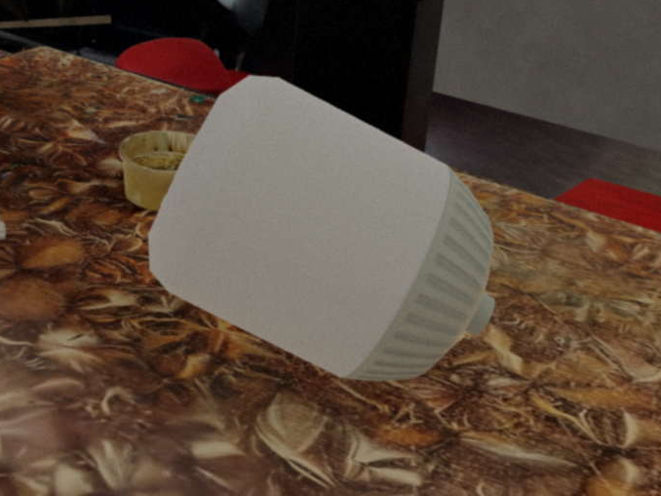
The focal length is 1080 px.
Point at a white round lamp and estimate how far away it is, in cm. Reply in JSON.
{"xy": [348, 229], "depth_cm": 51.0}
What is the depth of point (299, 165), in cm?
51.2
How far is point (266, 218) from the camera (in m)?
0.507
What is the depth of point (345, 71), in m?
1.330
